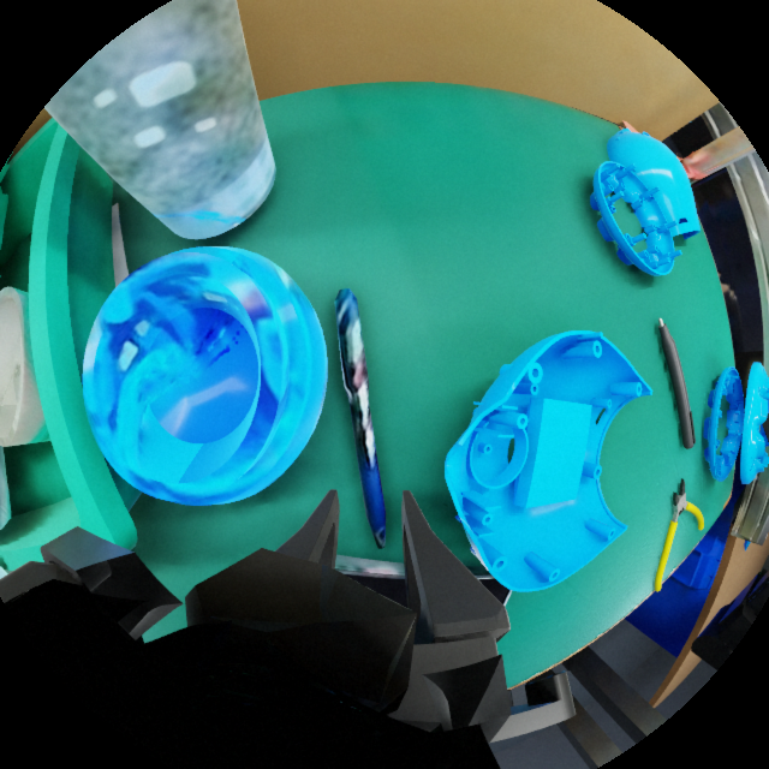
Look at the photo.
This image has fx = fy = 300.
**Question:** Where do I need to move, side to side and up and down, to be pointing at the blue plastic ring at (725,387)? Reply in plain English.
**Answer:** The sideways and vertical offset from the gripper's axis to the blue plastic ring at (725,387) is 15.8 inches to the right and 0.6 inches up.

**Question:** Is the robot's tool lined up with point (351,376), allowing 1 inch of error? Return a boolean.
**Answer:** False

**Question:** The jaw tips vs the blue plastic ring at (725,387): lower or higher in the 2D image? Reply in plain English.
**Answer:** The jaw tips are lower in the 2D image.

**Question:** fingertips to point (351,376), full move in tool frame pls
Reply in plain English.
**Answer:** The fingertips will meet point (351,376) after a gripper-frame move of 0.4 inches to the left, 1.6 inches up and 1.7 inches forward.

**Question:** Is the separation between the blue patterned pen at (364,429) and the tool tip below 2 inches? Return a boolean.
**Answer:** True

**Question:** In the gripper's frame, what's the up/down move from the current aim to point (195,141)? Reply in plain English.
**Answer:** The up/down offset of point (195,141) from the tool axis, in the gripper frame, is 6.0 inches up.

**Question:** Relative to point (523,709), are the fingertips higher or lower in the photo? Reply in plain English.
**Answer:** The fingertips are higher in the photo.

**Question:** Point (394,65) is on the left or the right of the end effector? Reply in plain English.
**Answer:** With respect to the fingers, point (394,65) is located on the right.

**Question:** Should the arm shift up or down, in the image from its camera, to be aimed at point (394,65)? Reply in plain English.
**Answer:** The gripper, to aim squarely at point (394,65), must move in the image up.

